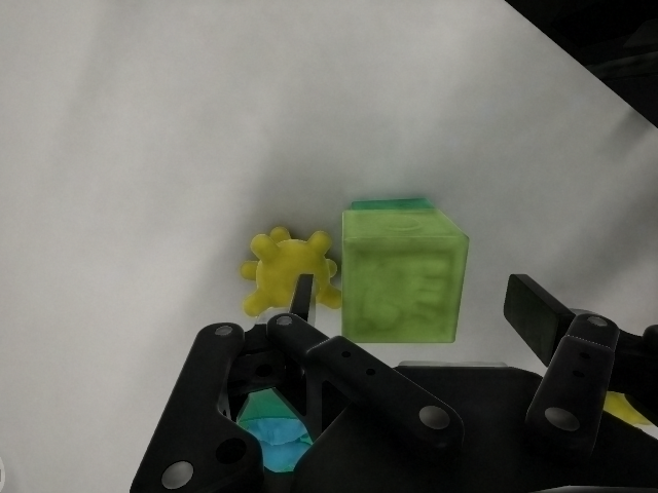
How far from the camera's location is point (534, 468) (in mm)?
69

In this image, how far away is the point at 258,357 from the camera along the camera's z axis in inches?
4.35

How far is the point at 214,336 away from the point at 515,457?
0.082 m

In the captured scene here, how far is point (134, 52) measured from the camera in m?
0.227

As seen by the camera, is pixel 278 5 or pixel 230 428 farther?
pixel 278 5

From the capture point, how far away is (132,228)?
0.267 m

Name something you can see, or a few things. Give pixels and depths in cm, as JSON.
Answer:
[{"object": "light green block", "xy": [419, 273], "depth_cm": 15.7}]

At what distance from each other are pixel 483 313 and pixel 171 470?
0.268 meters

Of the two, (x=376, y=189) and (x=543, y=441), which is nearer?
(x=543, y=441)

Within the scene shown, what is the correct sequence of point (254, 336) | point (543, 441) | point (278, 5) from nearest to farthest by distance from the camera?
point (543, 441) → point (254, 336) → point (278, 5)

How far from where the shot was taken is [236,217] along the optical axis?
0.262 meters

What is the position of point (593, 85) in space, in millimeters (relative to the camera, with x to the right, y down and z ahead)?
(169, -102, 227)

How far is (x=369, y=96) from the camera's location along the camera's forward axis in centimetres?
23.2

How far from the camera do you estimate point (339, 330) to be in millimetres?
294

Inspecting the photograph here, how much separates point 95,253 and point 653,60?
434 mm

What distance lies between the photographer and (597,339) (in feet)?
0.340

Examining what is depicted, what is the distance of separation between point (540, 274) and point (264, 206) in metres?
0.215

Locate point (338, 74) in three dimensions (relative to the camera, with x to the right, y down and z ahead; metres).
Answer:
(0.006, -0.110, 0.228)
